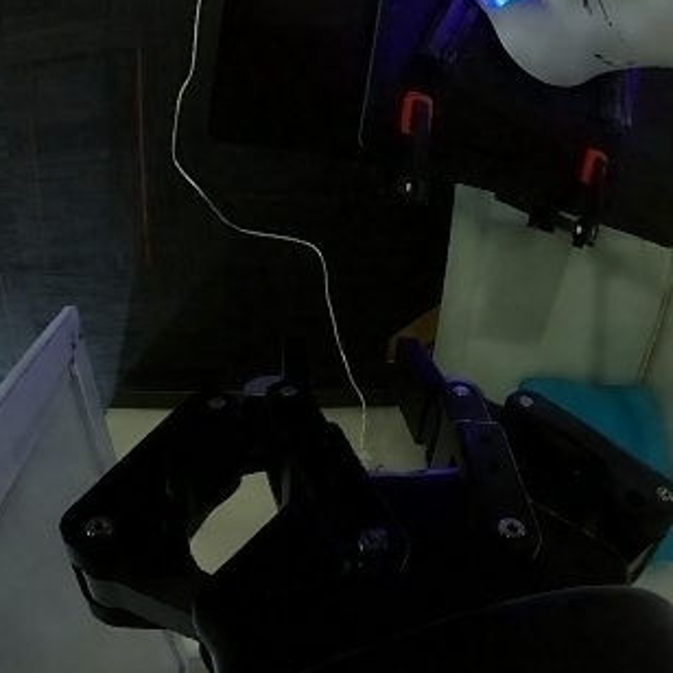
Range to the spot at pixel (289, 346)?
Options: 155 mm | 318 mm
155 mm
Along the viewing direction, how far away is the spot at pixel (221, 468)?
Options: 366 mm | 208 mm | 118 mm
118 mm
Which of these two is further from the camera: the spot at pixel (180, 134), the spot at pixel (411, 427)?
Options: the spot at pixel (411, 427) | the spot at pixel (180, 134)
the spot at pixel (180, 134)
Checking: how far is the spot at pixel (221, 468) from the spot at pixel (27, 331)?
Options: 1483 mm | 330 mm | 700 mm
1483 mm
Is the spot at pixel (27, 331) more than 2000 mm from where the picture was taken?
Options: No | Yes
No
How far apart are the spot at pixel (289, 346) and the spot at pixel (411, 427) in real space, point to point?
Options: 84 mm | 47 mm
47 mm
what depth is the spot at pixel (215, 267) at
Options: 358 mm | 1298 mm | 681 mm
1298 mm
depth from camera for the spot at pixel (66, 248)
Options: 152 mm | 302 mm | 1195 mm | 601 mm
1195 mm
